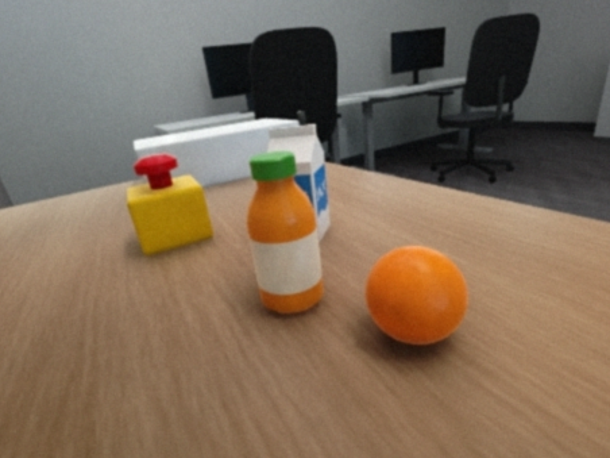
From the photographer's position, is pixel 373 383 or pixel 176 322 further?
pixel 176 322

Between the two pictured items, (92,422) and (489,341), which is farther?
(489,341)

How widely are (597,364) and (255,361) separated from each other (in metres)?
0.158

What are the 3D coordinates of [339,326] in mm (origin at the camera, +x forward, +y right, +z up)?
(197, 20, -56)

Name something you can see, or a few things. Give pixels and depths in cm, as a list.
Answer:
- toy juice bottle (271,229): 18.7 cm
- toy orange (416,303): 15.4 cm
- stop button (180,215): 31.8 cm

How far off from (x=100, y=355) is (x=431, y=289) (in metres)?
0.187

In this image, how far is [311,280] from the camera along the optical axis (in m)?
0.206

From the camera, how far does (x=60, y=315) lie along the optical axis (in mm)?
239

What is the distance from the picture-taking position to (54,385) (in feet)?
0.576

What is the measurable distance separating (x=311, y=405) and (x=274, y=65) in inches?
66.34

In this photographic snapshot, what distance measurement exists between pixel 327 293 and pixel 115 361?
0.133 m

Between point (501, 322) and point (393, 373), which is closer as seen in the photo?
point (393, 373)

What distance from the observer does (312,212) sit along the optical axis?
20.0cm

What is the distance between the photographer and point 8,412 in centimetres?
16.2

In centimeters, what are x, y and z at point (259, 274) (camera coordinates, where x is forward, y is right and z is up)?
(20.7, -2.8, -2.8)

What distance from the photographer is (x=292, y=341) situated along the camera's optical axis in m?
0.189

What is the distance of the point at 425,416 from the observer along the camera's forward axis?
5.48 inches

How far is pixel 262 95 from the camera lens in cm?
163.8
